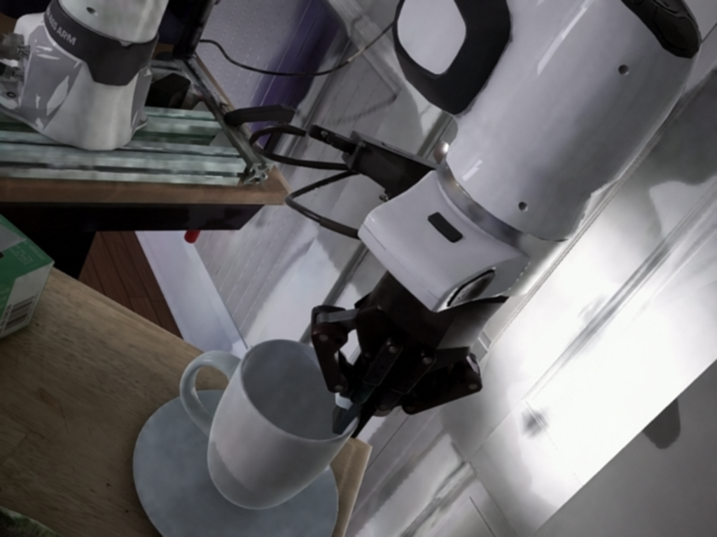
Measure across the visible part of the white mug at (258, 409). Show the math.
True size: about 11.8 cm
Opposite edges: (215, 350), (312, 482)
Size in the image = sqrt((312 - 215)^2 + (482 - 350)^2) = 164 px
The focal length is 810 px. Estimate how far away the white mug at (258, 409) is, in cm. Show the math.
Distance = focal length * true size / size in the image = 810 * 11.8 / 164 = 58.3 cm
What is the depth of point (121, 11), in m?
0.863
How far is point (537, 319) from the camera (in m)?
1.253
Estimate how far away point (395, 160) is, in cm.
52.6
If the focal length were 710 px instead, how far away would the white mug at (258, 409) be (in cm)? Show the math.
Distance = focal length * true size / size in the image = 710 * 11.8 / 164 = 51.1 cm
